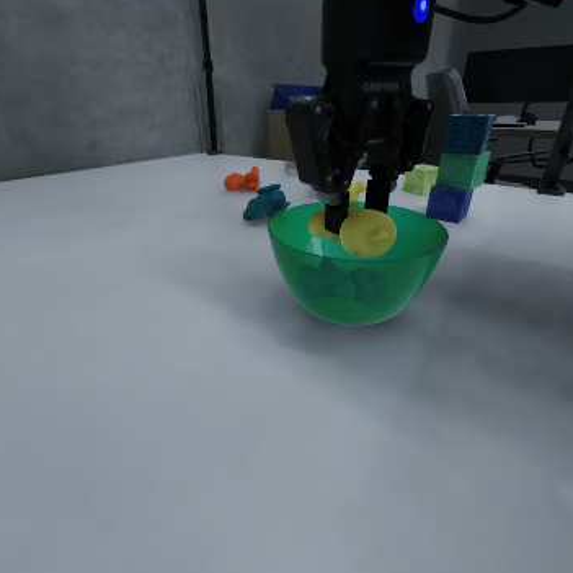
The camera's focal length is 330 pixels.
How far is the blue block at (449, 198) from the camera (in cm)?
51.9
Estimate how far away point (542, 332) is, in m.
0.281
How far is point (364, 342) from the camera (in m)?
0.273
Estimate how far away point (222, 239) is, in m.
0.485
